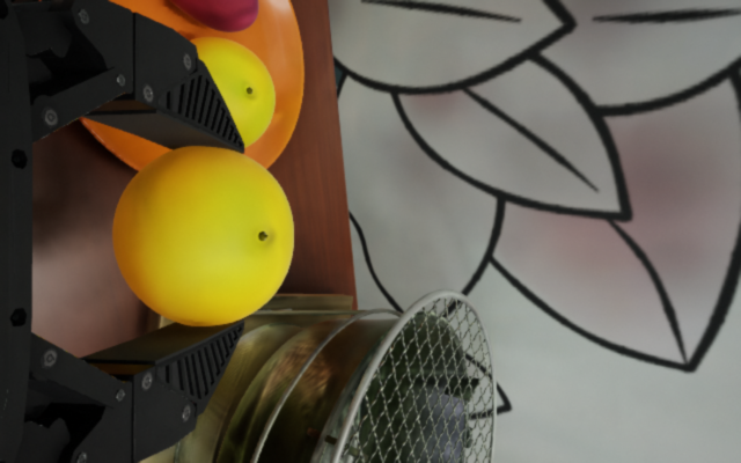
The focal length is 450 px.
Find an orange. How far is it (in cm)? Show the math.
Position in the image: (217, 234)
Opposite edges: (112, 236), (293, 236)
Size in pixels = 293 − 112 = 181 px
Actual size ≈ 6.7 cm
Distance = focal length × actual size / size in pixels = 450 × 6.7 / 181 = 16.7 cm
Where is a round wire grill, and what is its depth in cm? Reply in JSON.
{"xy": [338, 454], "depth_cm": 19.4}
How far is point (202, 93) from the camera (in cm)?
15.9
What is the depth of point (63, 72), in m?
0.113
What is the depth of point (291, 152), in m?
0.415
